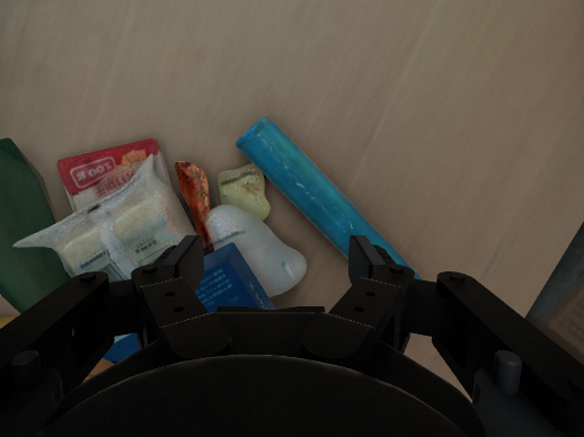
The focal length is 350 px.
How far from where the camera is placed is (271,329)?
0.304 ft

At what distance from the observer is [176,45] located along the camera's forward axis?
13.42 inches

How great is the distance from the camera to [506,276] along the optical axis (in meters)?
0.432

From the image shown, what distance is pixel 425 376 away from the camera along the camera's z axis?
77 millimetres

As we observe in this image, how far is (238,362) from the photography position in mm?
41

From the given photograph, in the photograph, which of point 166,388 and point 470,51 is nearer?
point 166,388

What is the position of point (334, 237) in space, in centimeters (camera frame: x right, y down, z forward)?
(4.3, 1.6, 36.6)

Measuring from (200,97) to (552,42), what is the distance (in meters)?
0.373

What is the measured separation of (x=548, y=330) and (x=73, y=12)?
1566mm

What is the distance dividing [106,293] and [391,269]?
96 mm

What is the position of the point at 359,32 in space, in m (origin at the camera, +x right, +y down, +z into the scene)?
(0.069, -0.194, 0.343)

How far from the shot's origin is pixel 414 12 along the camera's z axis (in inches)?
13.36

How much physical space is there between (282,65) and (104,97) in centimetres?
19.2

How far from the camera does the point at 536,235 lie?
417mm

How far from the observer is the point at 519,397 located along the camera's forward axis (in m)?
0.082

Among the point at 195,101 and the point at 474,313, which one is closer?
the point at 474,313

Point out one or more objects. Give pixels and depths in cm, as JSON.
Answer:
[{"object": "orange snack wrapper", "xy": [198, 207], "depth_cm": 35.9}, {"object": "blue tube", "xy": [271, 159], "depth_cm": 33.5}]

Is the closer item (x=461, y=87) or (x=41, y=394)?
(x=41, y=394)
